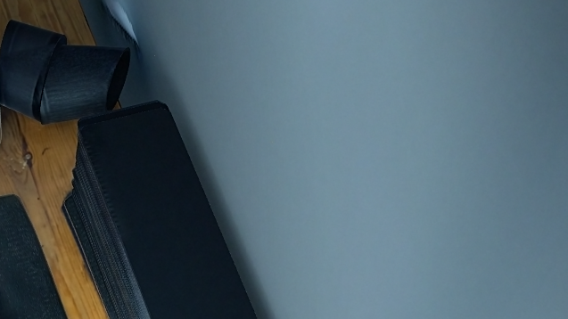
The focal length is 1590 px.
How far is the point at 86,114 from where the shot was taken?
6.098ft

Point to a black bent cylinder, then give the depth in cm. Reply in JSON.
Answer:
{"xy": [102, 71], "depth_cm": 183.4}

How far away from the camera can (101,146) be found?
1676 millimetres

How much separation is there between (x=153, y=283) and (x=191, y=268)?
42mm

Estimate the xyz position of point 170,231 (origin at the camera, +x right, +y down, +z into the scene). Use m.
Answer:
(-0.116, 0.074, 1.627)

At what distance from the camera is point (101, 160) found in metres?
1.67

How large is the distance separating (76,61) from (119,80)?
100 mm

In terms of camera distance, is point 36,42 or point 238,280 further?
point 36,42

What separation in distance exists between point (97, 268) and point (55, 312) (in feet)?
0.23

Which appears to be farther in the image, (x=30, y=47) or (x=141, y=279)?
(x=30, y=47)

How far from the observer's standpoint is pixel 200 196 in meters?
1.66

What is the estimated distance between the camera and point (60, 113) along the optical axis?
183.7 centimetres

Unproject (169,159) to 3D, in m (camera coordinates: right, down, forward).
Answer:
(-0.121, 0.000, 1.677)

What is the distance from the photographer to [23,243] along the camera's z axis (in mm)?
1781

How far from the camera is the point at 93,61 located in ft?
6.01

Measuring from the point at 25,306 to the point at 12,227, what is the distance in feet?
0.34

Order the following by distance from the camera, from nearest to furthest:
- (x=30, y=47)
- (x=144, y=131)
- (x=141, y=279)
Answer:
(x=141, y=279) < (x=144, y=131) < (x=30, y=47)

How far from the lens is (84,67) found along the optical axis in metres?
1.83
